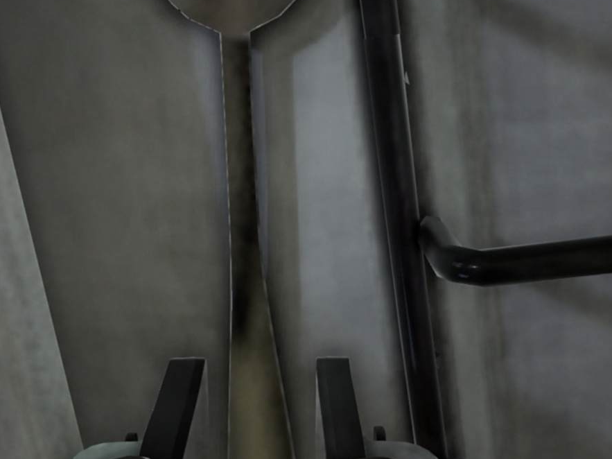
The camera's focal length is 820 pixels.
How far from the camera would you say the stove grate at (x=376, y=12) is? Tell me briefly.

About 15.7 centimeters from the camera.

How long would a straight line from the spot at pixel (x=134, y=127) to the spot at pixel (x=270, y=403) be? Tell me briefly.

Close to 6.6 centimeters.

How far off is the spot at pixel (x=308, y=29) from whoever took this picture? Answer in a sentence.

The depth is 16.2 centimeters.

which one closer to camera, the spot at pixel (x=490, y=441) or the spot at pixel (x=403, y=335)? Tell me briefly.

the spot at pixel (x=403, y=335)

Quick one: how much further out is the spot at pixel (x=470, y=417) than the spot at pixel (x=134, y=127)? Tell me briefly.

2.6 centimeters more distance.

camera to the spot at pixel (x=270, y=403) distance pls
Answer in a sentence.

Its depth is about 17.9 centimeters.

The stove grate at (x=376, y=12) and the spot at pixel (x=470, y=417): distance? Tell me briefly.

~9.8 centimeters

How far is it from the spot at pixel (x=490, y=441) over to the spot at pixel (x=90, y=348)? Tell me briefly.

Around 10.0 centimeters.

